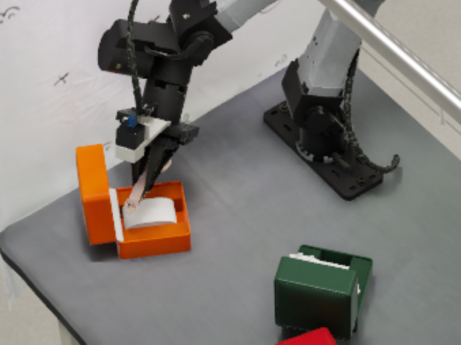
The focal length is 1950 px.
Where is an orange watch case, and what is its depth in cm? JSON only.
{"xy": [98, 205], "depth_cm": 260.2}
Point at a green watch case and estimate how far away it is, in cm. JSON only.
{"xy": [308, 284], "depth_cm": 245.5}
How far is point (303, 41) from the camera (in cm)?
290.9
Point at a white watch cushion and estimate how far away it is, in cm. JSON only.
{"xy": [165, 211], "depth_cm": 269.1}
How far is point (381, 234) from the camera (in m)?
2.676
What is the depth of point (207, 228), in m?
2.712
